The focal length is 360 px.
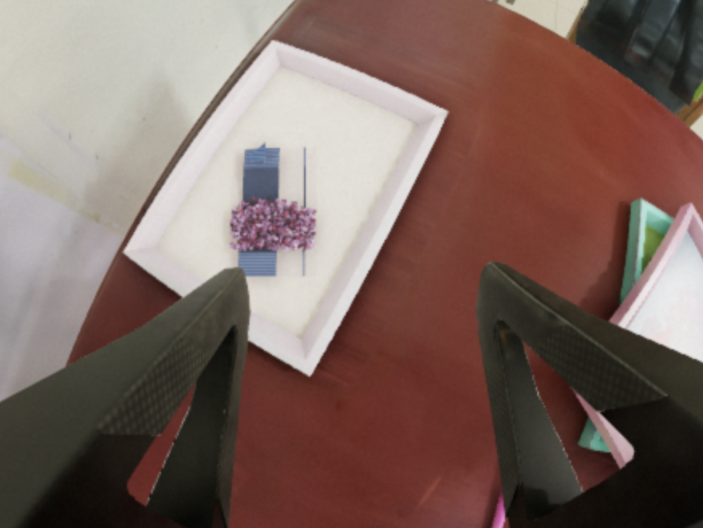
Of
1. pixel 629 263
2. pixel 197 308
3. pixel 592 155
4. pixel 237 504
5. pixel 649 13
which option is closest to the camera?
pixel 197 308

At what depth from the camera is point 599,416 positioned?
0.172 metres

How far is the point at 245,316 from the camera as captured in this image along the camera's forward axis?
8.6cm

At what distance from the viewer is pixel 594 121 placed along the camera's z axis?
0.769 feet

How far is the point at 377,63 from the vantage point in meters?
0.236

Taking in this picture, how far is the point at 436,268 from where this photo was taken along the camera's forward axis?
8.36 inches

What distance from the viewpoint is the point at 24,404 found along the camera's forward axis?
0.092 ft

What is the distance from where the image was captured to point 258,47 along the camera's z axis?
0.237 m

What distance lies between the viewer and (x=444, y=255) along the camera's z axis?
214 millimetres

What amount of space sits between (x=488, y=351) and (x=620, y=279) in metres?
0.207

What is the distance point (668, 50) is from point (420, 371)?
76.0cm

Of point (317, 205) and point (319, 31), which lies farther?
point (319, 31)

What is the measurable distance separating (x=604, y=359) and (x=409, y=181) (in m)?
0.174

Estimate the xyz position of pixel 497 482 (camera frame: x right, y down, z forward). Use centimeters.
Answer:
(9.4, 14.1, 19.1)

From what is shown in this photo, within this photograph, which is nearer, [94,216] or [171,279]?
[171,279]

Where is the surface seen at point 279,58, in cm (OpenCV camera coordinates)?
(-5.1, -14.6, 22.5)

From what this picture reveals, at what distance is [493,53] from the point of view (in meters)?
0.242

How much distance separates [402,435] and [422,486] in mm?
38

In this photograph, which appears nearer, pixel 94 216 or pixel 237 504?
pixel 237 504

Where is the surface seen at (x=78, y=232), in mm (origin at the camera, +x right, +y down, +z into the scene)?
(-409, -36, 432)

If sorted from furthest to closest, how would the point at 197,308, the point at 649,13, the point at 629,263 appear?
1. the point at 649,13
2. the point at 629,263
3. the point at 197,308

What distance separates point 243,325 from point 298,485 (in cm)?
15.8
